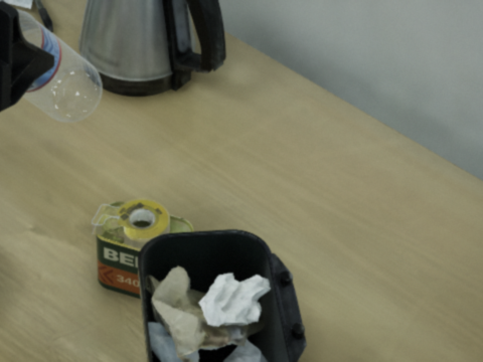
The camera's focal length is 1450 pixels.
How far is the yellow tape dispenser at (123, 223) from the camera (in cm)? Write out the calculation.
Real size ≈ 8.0 cm
Edge pixels: (91, 223), (170, 223)
Size in pixels = 170 - 91 = 79 px
Distance = focal length × real size / size in pixels = 1450 × 8.0 / 79 = 146.8 cm
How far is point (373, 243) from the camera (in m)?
1.603
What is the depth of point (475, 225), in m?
1.627
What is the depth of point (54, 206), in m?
1.629
